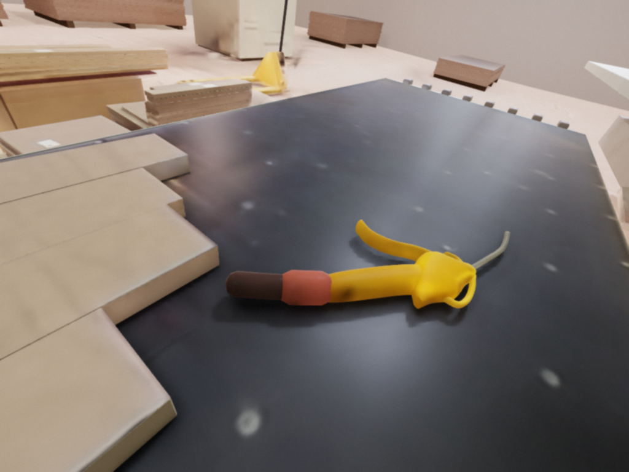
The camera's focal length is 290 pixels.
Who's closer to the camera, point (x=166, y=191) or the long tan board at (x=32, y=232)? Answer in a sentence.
Between point (x=166, y=191) and the long tan board at (x=32, y=232), the one closer to the camera is the long tan board at (x=32, y=232).
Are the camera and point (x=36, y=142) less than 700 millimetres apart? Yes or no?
no
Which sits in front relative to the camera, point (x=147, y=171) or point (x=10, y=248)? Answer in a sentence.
In the depth comparison of point (x=147, y=171) and point (x=10, y=248), the closer one is point (x=10, y=248).
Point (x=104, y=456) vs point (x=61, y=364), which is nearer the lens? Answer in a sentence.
Between point (x=104, y=456) and point (x=61, y=364), the one that comes first in depth is point (x=104, y=456).
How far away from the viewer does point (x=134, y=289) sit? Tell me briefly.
The scene depth at point (x=134, y=289) is 178 millimetres.
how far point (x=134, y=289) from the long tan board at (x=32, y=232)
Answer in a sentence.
Point (x=134, y=289) and the long tan board at (x=32, y=232) sit about 95 millimetres from each other.
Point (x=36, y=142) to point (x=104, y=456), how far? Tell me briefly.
From point (x=36, y=142) to point (x=104, y=456) it is 1366 millimetres.
